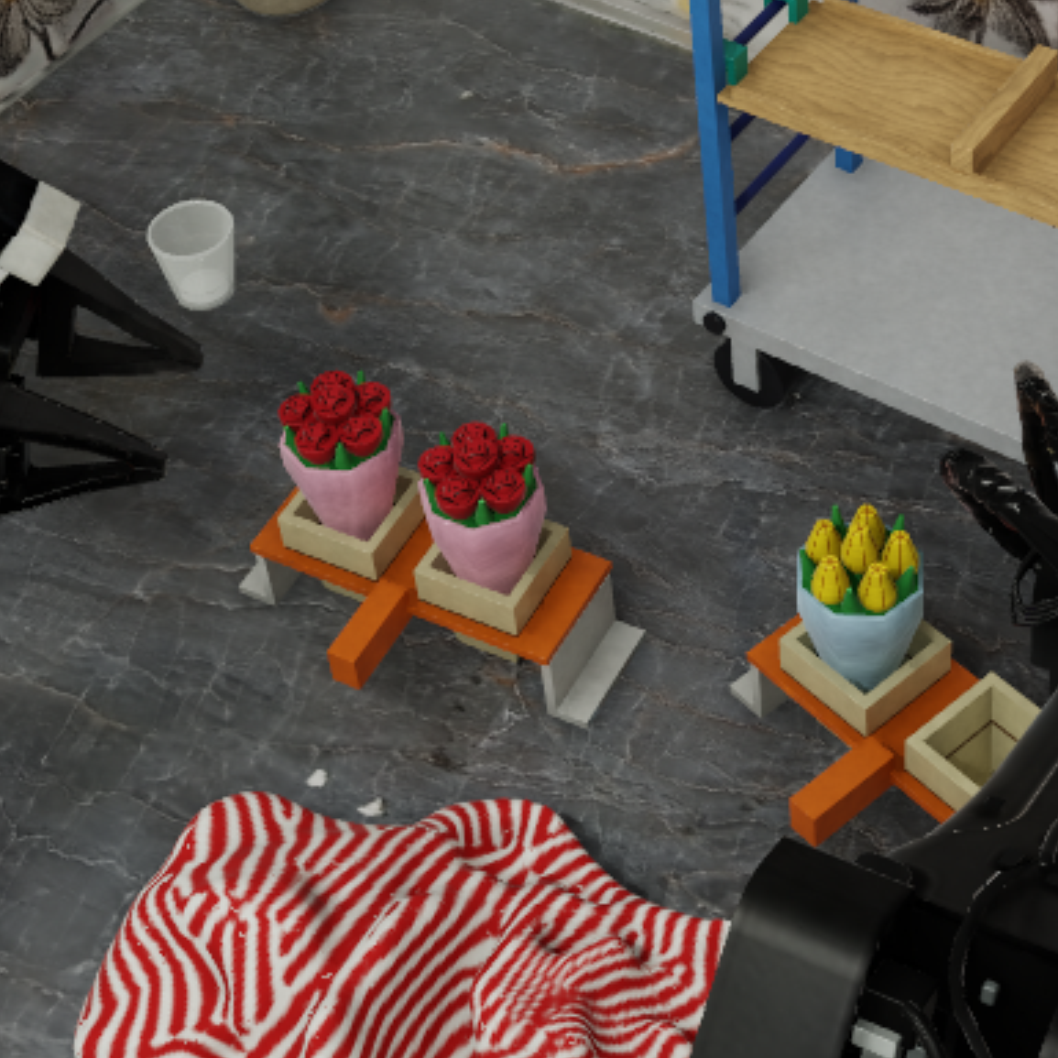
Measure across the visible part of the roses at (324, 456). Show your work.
True size: about 5.1 cm
Edge pixels: (283, 456), (401, 456)
Apparent size = 401 - 283 = 118 px
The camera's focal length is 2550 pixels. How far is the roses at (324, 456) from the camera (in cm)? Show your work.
Distance from the camera = focal length * true size / apparent size = 2550 * 5.1 / 118 = 110.2 cm
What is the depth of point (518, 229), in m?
1.36
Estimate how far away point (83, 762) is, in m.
1.13
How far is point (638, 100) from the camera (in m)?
1.43
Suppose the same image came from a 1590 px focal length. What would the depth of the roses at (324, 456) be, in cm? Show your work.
Distance from the camera = focal length * true size / apparent size = 1590 * 5.1 / 118 = 68.7 cm
